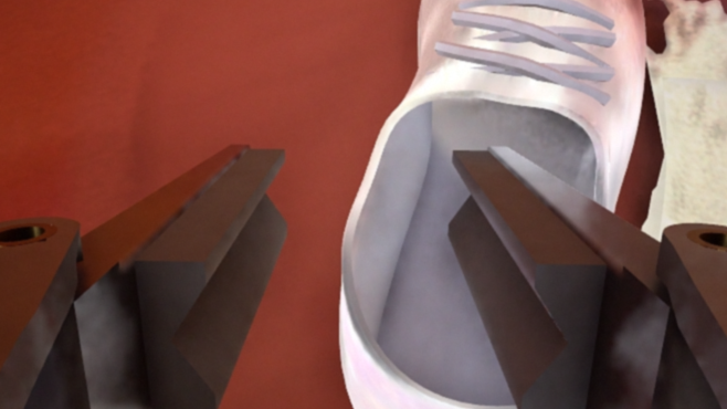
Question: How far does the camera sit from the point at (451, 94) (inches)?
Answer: 4.4 in

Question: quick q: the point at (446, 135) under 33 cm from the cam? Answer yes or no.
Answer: yes

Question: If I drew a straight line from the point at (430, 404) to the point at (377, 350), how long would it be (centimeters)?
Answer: 1.1 cm

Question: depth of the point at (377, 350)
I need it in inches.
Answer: 3.4 in

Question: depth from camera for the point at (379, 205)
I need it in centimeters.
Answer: 12.9 cm

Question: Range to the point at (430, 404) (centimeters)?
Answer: 8.2 cm

